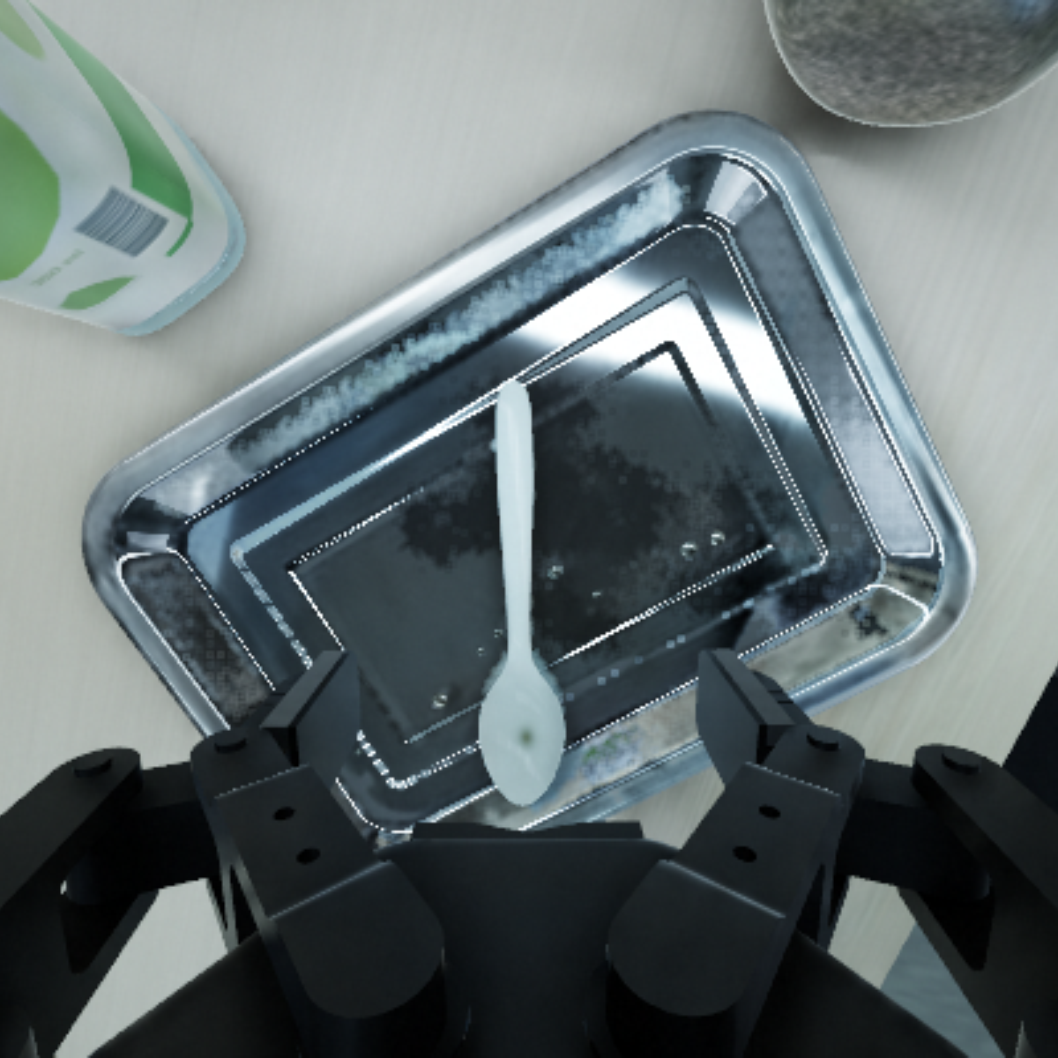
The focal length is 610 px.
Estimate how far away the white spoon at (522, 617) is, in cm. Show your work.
Real span ≈ 14.9 cm
Endpoints: (522, 386), (522, 806)
Apparent span = 806 - 386 = 420 px
Depth = focal length × real span / apparent span = 610 × 14.9 / 420 = 21.6 cm
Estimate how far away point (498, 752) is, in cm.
22.2
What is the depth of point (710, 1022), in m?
0.05
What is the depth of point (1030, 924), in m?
0.07
